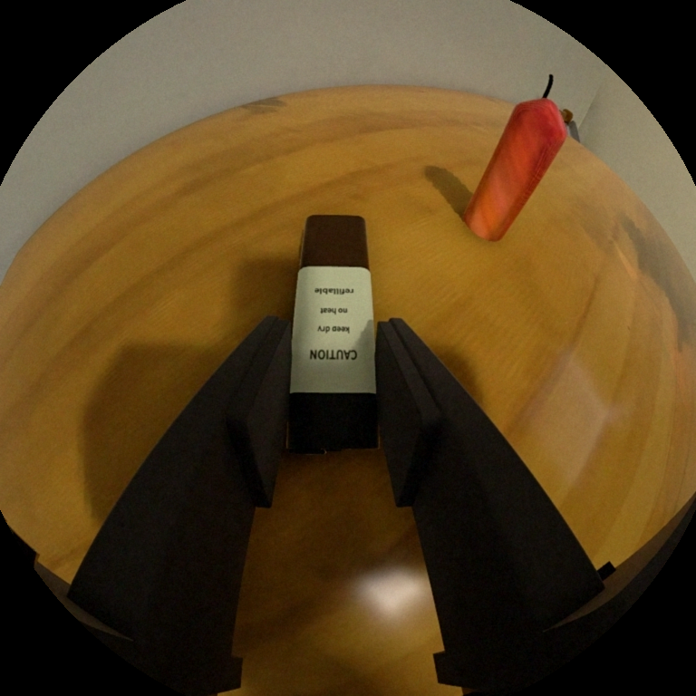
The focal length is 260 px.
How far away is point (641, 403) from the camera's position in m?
0.09

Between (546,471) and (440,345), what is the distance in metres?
0.07

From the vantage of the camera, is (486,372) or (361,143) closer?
(486,372)

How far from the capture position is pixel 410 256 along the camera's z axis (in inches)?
4.31

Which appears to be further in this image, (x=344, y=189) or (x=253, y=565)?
(x=344, y=189)

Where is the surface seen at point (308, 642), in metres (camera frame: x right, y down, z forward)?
(-0.013, 0.100, 0.049)

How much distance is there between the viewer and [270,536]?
65 millimetres

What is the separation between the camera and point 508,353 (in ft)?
0.31

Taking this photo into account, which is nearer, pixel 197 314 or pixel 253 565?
pixel 253 565

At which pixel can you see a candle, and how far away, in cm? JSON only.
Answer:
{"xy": [527, 145], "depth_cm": 6.6}

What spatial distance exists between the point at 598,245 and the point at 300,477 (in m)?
0.27

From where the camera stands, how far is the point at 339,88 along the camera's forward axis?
232 mm

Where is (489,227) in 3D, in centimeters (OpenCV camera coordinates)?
(7.2, -6.1, 11.2)

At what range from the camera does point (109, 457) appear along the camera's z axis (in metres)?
0.07

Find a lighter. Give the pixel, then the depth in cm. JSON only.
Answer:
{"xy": [349, 421], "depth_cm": 6.5}

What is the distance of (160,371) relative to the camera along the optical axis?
0.08 meters

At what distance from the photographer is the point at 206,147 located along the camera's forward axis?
149mm

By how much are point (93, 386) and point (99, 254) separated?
9.0 cm

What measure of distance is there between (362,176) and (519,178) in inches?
3.46
